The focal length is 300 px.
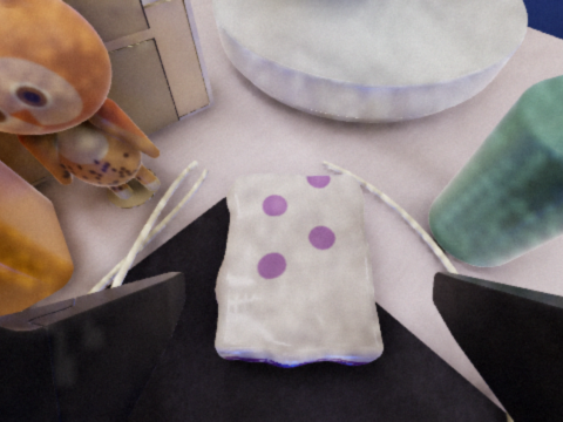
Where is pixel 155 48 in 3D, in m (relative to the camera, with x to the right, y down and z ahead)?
(-0.061, -0.079, 0.145)

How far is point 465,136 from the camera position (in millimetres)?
177

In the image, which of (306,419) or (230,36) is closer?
(306,419)

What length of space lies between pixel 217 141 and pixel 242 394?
0.129 meters

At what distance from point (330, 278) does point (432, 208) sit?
2.87 inches

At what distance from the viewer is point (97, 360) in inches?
2.34

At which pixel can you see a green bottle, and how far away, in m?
(506,199), 0.099 m

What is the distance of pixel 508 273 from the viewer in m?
0.134

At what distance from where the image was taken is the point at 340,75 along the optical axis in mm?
153

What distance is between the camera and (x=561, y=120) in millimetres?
80

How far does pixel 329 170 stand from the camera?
16.5 cm

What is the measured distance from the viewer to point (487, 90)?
0.199 m

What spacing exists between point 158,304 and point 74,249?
0.089m

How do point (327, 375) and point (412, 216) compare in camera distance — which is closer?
point (327, 375)

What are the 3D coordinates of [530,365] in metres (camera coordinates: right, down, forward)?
(0.053, 0.033, 0.063)

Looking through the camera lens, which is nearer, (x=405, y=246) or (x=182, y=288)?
(x=182, y=288)

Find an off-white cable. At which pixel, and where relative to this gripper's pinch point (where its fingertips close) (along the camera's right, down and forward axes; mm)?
(138, 242), offset (-71, -13, 31)

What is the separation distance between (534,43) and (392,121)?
6.03 inches

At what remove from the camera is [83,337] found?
56mm
